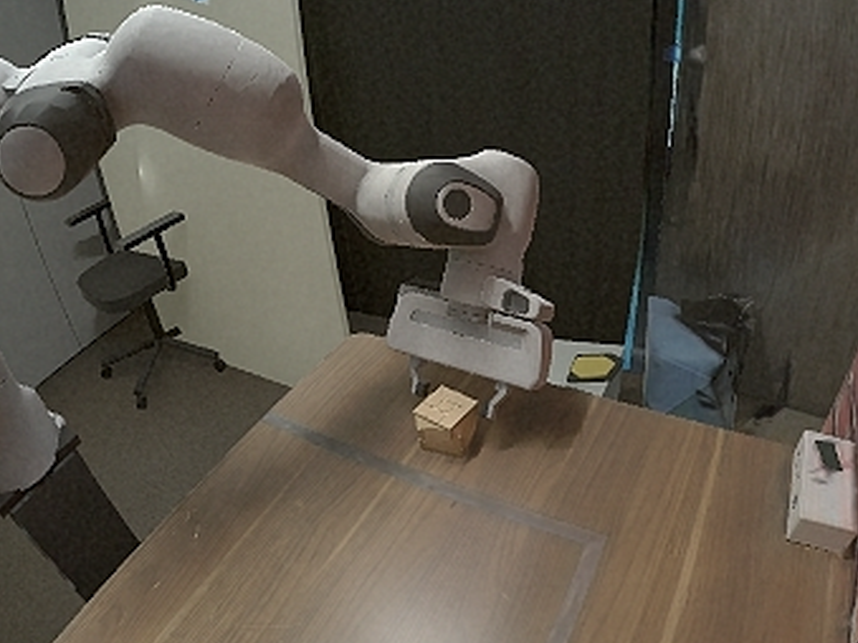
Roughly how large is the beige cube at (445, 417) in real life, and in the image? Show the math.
Real span ≈ 7.8 cm
Edges: (432, 452), (456, 392)
Apparent span = sqrt((456 - 432)^2 + (452 - 392)^2) = 65 px
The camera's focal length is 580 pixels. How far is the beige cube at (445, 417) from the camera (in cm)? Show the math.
Distance = focal length * real span / apparent span = 580 * 7.8 / 65 = 69.6 cm
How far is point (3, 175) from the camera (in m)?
0.345
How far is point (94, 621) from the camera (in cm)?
47.6
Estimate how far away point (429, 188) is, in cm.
55.8
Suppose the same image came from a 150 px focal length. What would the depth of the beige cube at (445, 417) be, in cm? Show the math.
Distance = focal length * real span / apparent span = 150 * 7.8 / 65 = 18.0 cm
